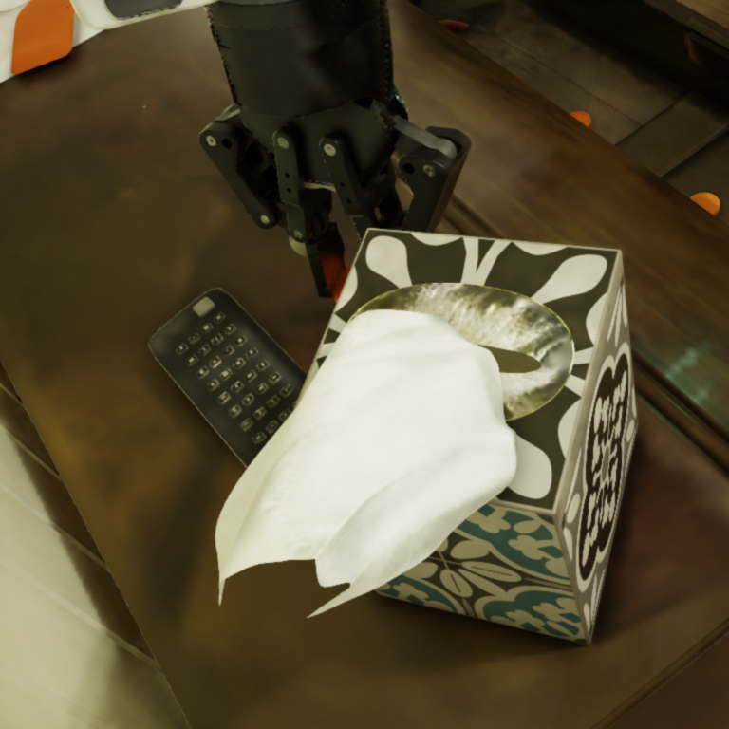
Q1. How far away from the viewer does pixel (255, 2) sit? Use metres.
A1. 0.392 meters

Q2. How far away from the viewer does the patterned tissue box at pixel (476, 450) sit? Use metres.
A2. 0.331 meters

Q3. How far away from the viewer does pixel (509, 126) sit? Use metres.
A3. 0.809 meters

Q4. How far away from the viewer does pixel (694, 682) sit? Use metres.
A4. 0.448 meters

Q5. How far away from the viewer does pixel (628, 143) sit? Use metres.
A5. 1.072 meters

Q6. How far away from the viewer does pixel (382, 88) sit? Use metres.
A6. 0.429 meters

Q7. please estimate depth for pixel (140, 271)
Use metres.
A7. 0.640 meters

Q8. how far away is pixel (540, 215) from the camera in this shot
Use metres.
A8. 0.642 meters

